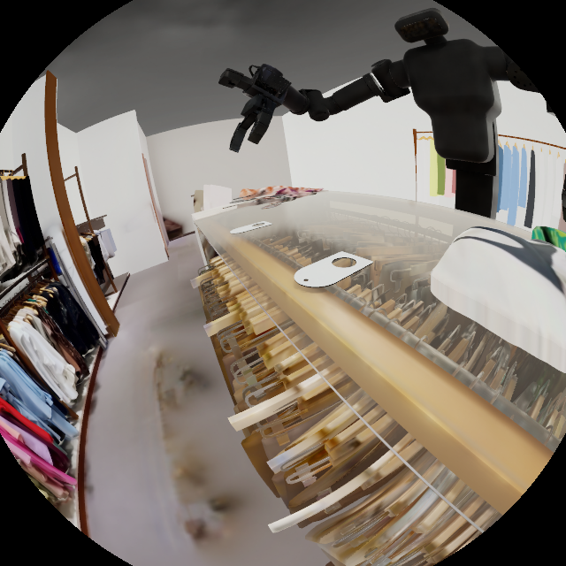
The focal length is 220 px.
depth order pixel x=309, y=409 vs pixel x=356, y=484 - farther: Pixel x=309, y=409.
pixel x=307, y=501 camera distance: 5 inches.
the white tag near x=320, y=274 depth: 9 inches.
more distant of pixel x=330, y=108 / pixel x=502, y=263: Pixel x=330, y=108.
